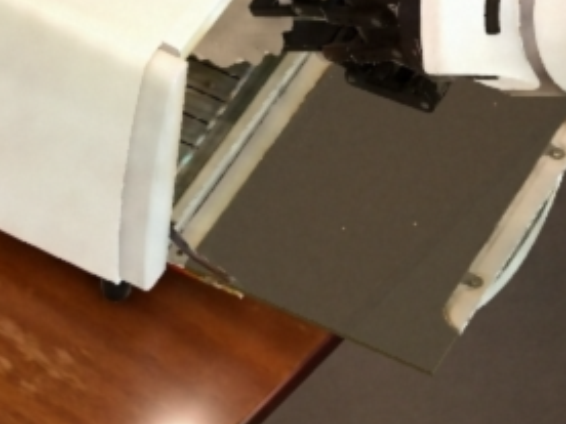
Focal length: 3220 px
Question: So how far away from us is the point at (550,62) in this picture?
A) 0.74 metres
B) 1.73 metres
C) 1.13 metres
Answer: B

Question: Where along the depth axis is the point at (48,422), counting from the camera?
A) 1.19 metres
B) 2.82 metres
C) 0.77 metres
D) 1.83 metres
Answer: D

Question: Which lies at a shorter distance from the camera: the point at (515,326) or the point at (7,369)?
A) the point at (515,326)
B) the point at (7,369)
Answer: B

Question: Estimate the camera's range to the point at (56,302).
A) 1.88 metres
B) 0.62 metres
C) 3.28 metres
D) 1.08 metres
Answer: A

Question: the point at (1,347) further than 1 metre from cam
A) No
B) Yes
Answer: B

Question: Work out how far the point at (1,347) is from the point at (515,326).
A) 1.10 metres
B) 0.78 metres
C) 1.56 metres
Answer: A

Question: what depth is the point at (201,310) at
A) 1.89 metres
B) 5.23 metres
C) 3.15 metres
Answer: A

